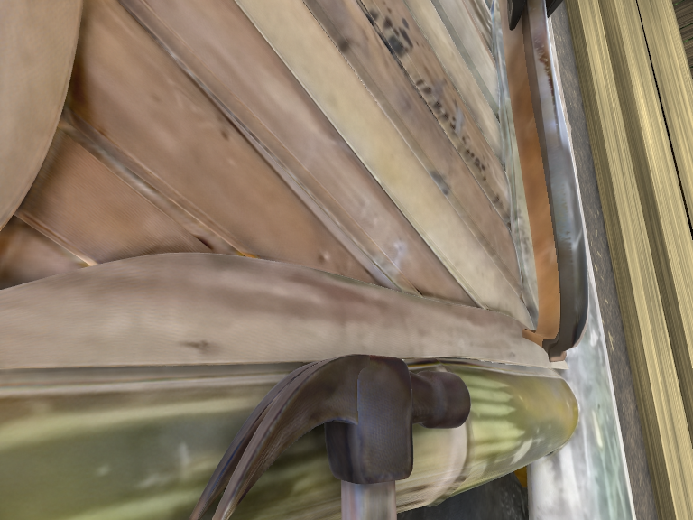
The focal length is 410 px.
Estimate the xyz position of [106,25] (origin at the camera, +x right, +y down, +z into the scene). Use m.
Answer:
(-0.086, -0.084, 0.148)

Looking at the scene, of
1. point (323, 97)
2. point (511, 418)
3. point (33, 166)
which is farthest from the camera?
point (511, 418)

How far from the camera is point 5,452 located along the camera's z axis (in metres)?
0.098

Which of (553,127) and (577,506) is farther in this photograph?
(577,506)

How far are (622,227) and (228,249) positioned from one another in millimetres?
1214

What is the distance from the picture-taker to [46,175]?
0.413 ft

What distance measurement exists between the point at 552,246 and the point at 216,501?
22.5 centimetres

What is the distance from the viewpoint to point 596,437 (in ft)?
1.034

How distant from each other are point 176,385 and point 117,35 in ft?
0.413

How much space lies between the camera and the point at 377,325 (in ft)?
0.635

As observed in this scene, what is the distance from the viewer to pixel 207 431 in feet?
0.425

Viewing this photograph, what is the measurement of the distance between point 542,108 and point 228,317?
0.686ft

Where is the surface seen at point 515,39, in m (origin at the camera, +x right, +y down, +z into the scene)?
(0.115, -0.149, 0.281)

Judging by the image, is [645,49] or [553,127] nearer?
[553,127]

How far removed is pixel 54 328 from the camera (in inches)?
4.28

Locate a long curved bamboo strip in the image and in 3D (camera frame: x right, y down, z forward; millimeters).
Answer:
(527, 100), at (118, -104, 270)

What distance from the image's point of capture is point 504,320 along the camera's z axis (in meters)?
0.280

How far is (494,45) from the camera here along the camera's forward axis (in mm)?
377
